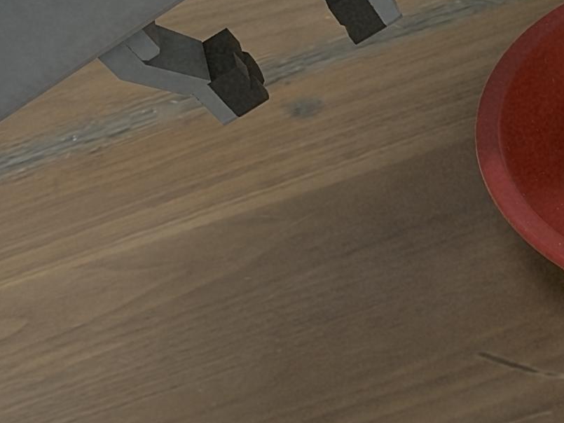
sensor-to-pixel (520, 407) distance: 34.9cm
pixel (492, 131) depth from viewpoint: 35.8cm
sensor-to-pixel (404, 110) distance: 45.6cm
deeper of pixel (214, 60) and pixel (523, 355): pixel (523, 355)
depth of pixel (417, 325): 38.1cm
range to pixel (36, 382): 40.6cm
